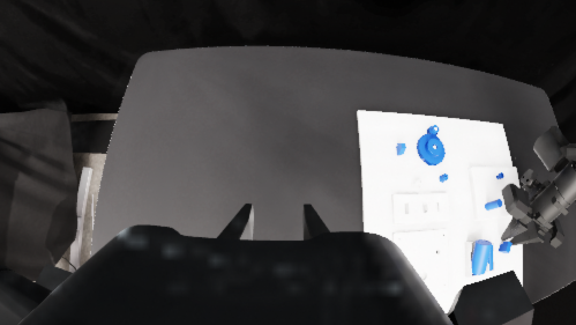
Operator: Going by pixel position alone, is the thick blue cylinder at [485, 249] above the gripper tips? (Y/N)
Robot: N
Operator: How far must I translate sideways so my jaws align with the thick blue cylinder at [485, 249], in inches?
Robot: 13.5 inches right
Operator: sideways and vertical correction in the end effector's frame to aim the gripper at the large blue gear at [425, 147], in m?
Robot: 0.260 meters right / 0.117 meters down
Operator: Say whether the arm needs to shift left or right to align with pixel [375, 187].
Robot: right
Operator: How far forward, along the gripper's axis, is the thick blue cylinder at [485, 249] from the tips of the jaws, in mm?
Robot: ~97 millimeters
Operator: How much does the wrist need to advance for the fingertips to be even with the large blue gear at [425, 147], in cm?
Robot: ~27.5 centimeters
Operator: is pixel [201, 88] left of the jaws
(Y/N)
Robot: Y
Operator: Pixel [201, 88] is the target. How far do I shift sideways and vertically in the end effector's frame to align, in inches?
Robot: 6.7 inches left / 1.7 inches down
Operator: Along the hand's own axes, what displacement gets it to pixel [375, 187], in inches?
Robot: 6.0 inches right / 6.6 inches down / 8.9 inches forward
